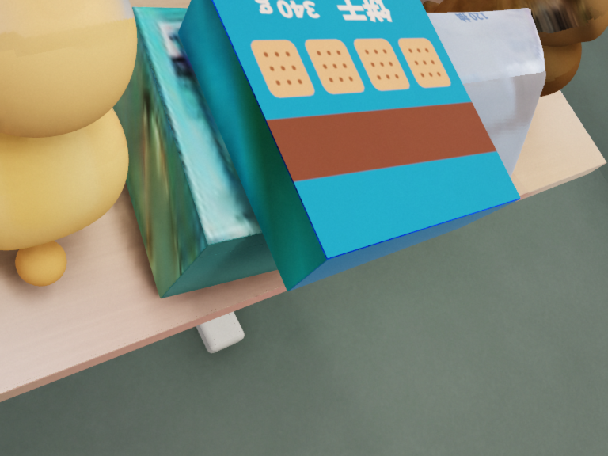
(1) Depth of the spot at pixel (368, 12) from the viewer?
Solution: 16.2 inches.
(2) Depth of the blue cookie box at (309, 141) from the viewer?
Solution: 13.7 inches.
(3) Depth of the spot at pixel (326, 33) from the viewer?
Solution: 15.2 inches.
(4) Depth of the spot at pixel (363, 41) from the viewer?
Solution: 15.7 inches.
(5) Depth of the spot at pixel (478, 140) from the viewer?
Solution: 16.2 inches.
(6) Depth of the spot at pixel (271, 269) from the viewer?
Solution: 18.2 inches.
